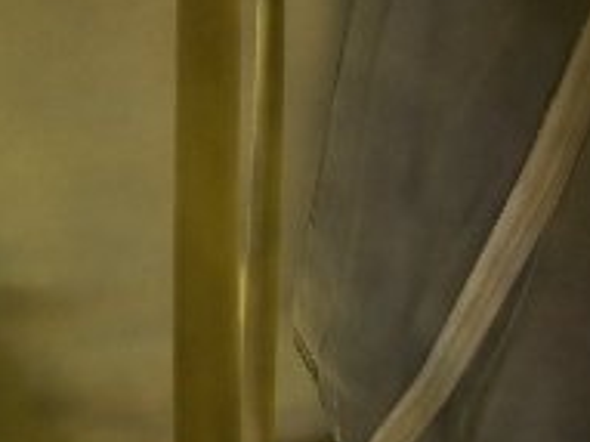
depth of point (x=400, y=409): 56.1 centimeters
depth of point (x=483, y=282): 42.5 centimeters
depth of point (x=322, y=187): 60.2 centimeters
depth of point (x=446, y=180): 44.4 centimeters
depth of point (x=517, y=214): 38.3 centimeters
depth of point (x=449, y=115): 42.5 centimeters
